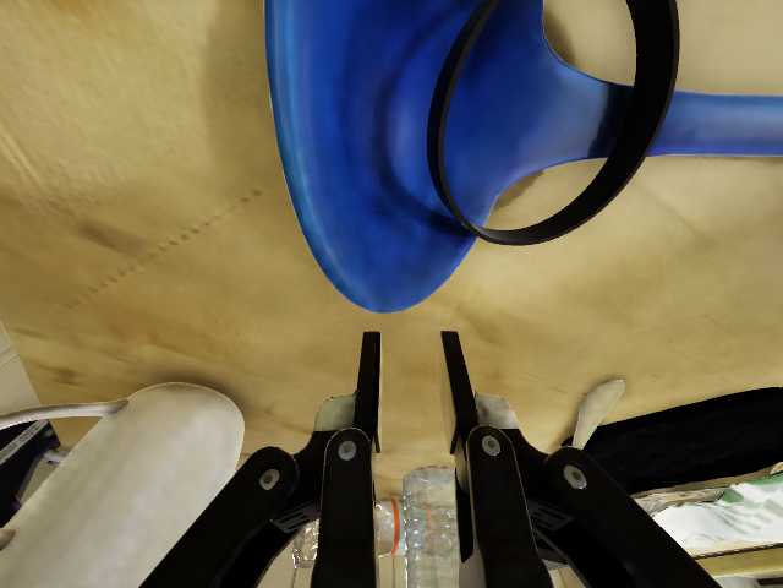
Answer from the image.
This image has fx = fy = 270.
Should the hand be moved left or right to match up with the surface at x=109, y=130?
left
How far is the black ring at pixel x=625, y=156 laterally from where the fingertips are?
0.057 meters right
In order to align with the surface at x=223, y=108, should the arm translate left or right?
left
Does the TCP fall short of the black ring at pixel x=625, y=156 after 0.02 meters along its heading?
nope
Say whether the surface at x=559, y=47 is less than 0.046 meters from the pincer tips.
nope
